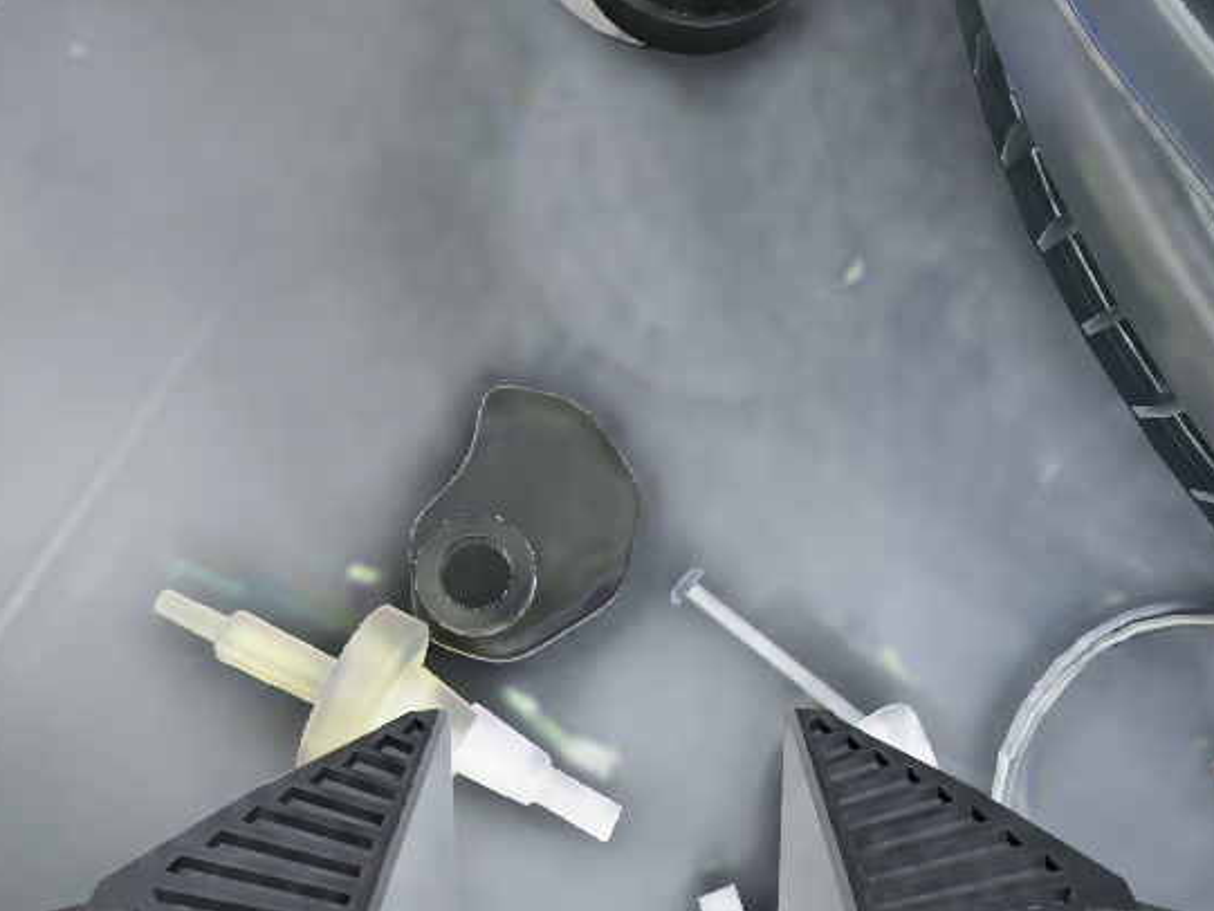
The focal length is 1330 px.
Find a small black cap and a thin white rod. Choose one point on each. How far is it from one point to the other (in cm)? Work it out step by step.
Small black cap: pixel (508, 508), depth ≈ 21.0 cm
Thin white rod: pixel (721, 613), depth ≈ 21.4 cm
Difference across the image ≈ 3.8 cm
Depth difference = 21.4 − 21.0 = 0.4 cm
Total distance = √(difference across the image² + depth difference²) = √(3.8² + 0.4²) = 3.8 cm
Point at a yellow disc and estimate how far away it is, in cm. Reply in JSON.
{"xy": [357, 685], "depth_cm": 18.6}
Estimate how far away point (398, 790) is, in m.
0.133
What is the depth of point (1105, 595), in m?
0.225
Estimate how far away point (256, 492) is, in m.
0.216
